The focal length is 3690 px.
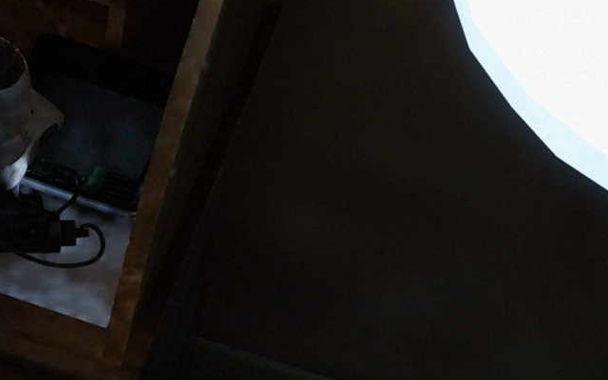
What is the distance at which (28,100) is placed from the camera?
11.617ft

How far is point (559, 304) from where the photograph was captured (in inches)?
173.68

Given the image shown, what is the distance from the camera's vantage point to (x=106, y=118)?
392.3cm

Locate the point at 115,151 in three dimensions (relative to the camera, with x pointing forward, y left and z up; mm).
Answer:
(3903, 200, 40)

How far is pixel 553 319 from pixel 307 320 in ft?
1.05

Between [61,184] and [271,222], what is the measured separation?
656 millimetres

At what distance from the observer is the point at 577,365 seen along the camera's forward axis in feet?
14.71

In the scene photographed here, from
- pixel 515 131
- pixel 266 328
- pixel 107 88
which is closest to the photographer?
pixel 107 88

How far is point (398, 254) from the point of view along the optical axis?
174.17 inches

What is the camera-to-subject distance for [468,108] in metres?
4.21

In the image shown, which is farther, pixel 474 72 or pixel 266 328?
pixel 266 328

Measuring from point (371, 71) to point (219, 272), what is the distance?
448 millimetres

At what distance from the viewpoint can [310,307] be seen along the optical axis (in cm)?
454.2

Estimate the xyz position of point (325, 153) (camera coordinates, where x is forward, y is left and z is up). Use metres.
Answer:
(4.328, -0.025, 0.043)

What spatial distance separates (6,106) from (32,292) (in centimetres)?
32.9

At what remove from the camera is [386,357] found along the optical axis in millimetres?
4572

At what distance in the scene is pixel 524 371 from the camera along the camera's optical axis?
4520 millimetres

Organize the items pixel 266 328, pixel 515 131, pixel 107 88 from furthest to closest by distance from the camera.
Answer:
pixel 266 328 > pixel 515 131 > pixel 107 88

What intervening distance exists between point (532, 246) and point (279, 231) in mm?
317

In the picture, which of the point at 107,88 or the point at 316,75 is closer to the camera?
the point at 107,88

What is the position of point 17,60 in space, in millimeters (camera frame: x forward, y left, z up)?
(3519, 273, 123)

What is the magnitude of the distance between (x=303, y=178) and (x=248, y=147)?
0.249ft

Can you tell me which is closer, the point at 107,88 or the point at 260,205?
the point at 107,88
